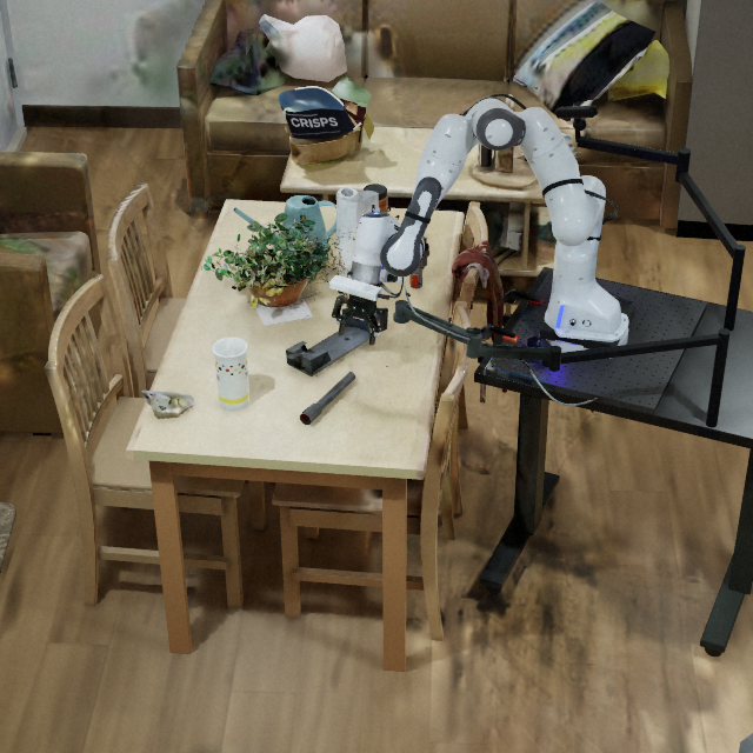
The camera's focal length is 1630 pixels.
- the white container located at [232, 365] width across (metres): 0.08
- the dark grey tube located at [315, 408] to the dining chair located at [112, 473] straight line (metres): 0.68
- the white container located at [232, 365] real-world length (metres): 0.19
